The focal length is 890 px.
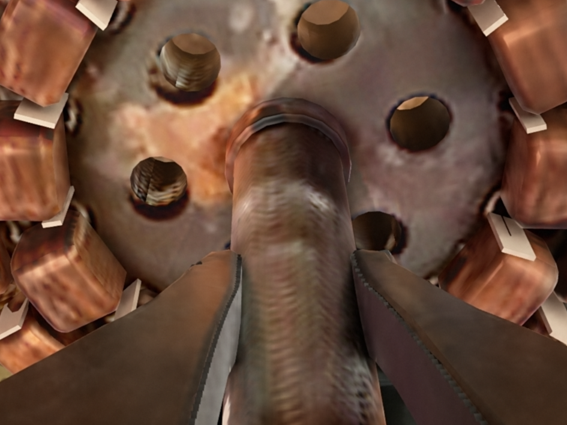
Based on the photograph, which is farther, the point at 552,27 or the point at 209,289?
the point at 552,27

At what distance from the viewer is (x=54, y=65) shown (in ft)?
0.409

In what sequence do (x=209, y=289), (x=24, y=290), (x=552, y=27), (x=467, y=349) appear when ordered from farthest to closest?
(x=24, y=290), (x=552, y=27), (x=209, y=289), (x=467, y=349)

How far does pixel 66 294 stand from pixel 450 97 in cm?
6.9

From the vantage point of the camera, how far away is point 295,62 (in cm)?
13.8

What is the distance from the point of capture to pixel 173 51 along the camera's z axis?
150 millimetres

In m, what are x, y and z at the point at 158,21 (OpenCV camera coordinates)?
(-0.019, -0.029, 0.134)

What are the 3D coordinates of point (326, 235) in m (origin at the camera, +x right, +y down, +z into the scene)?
(0.005, 0.003, 0.110)

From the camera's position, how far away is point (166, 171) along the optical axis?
0.527ft

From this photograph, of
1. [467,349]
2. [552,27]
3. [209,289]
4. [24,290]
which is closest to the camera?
[467,349]

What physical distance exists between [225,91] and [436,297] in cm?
6.3

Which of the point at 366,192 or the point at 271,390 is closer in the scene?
the point at 271,390

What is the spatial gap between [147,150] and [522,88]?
0.059 meters

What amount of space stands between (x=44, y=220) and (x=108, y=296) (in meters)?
0.017

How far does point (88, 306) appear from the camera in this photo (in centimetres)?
14.7

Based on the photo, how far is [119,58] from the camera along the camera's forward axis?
0.448 ft

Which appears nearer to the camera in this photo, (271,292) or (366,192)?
(271,292)

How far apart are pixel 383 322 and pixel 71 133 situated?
0.242 feet

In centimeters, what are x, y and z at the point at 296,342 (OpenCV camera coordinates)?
(0.1, 1.3, 9.1)

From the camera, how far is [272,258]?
105 millimetres

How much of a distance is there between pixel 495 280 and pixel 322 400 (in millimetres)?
69

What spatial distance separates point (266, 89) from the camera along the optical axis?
0.140 metres

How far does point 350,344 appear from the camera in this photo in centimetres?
9.4
